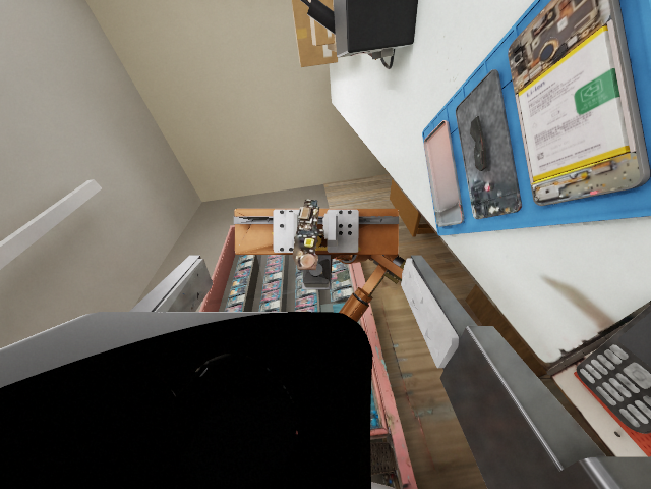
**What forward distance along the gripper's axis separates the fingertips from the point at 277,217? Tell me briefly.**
100 mm more.

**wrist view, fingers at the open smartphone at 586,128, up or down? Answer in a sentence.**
Move up in the image.

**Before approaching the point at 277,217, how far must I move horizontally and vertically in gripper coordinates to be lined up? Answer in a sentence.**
To line the gripper up with the point at 277,217 in its own frame, it should move 34 mm to the left and 19 mm down.

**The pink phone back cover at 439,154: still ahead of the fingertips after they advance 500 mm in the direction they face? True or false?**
false

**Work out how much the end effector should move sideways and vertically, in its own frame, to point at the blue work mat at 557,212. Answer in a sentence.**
Shift 223 mm to the right and 19 mm down.

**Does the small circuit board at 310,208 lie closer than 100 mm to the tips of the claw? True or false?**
true

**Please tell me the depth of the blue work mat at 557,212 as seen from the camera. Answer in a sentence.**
It's 200 mm away.

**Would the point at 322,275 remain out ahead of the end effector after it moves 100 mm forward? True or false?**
false

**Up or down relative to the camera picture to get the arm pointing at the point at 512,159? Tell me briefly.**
Up, toward the point at 512,159.

